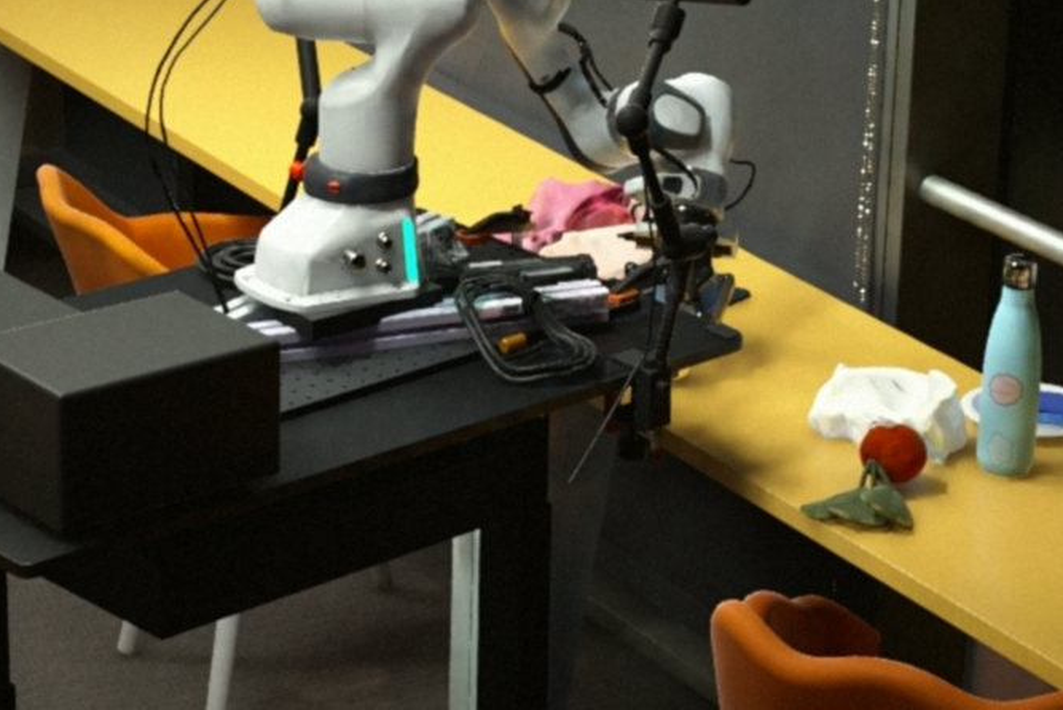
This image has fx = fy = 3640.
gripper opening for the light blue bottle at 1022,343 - 0.2 feet.
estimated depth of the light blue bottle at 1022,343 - 13.9 feet.
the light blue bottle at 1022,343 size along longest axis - 0.8 feet.
